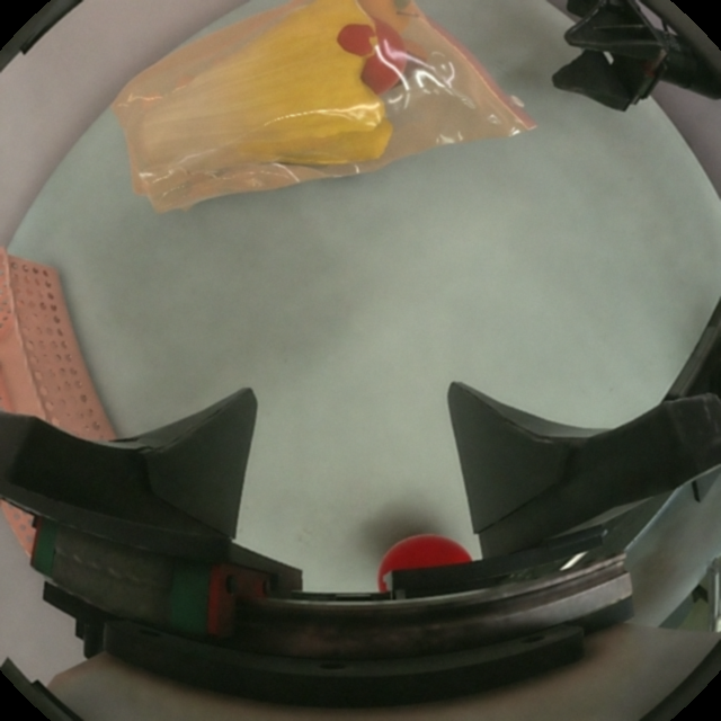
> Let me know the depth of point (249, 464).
26.1 centimeters.
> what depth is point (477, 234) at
24.5 centimeters.
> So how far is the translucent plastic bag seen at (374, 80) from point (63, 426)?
35.5 centimeters.
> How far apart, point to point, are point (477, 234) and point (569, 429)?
21.6 centimeters.
